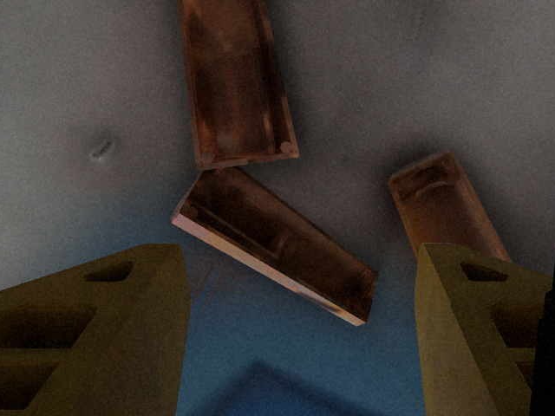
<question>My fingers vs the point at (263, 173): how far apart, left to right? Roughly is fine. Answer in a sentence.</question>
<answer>The left/right gap between the gripper fingers and the point at (263, 173) measures 1 cm left.</answer>
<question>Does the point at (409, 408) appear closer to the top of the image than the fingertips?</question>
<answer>No.</answer>
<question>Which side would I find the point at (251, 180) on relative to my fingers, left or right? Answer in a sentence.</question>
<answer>The lateral correction needed for the point at (251, 180) is to the left.</answer>
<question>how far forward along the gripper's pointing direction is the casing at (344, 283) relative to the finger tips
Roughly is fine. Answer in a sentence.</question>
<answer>The approach depth from the fingertips to the casing at (344, 283) is about 4 cm.</answer>
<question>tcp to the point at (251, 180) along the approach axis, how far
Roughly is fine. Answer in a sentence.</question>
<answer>The approach depth from the fingertips to the point at (251, 180) is about 5 cm.</answer>
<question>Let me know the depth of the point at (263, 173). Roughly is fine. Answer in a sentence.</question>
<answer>From where the picture was taken, the point at (263, 173) is about 16 cm away.</answer>
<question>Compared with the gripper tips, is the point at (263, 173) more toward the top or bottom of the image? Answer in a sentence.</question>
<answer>The point at (263, 173) is closer to the top edge than the gripper tips.</answer>
